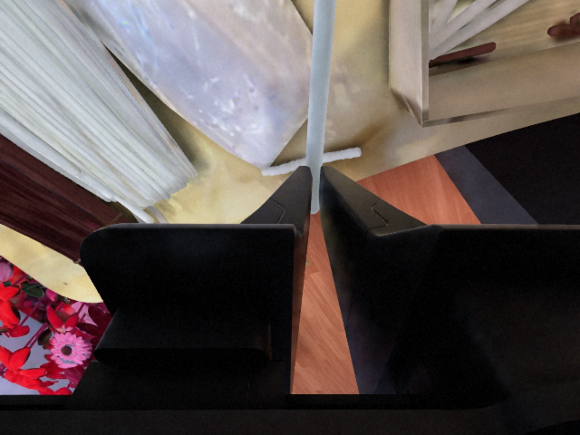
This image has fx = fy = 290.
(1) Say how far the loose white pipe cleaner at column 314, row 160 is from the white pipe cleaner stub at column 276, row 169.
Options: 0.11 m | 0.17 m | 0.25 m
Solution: 0.11 m
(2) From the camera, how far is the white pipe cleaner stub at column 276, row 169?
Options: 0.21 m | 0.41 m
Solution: 0.21 m
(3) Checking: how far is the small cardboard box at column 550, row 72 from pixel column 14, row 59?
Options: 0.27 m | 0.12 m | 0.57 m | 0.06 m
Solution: 0.27 m
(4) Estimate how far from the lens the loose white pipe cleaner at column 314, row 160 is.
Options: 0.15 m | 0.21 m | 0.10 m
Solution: 0.10 m
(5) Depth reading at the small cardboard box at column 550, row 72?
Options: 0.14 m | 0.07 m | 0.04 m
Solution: 0.14 m
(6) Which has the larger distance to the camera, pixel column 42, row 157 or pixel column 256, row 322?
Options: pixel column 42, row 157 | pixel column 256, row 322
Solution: pixel column 42, row 157
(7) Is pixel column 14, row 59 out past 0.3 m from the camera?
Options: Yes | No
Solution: No
